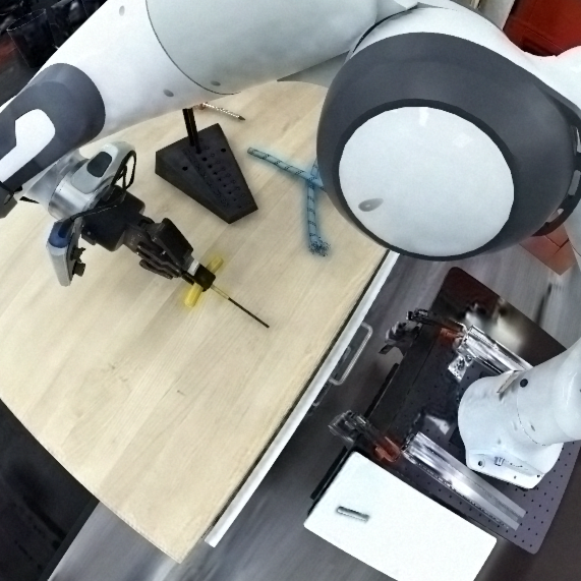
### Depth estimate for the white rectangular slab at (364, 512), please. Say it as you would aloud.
twenty inches

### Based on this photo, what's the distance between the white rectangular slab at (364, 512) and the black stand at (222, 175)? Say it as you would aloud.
twenty-four inches

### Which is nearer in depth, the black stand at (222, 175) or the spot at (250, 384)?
the spot at (250, 384)

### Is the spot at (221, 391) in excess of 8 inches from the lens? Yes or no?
yes

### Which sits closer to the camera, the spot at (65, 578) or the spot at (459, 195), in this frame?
the spot at (459, 195)

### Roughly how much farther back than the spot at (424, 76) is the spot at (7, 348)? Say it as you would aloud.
fifteen inches

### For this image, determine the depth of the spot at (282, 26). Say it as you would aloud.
six inches

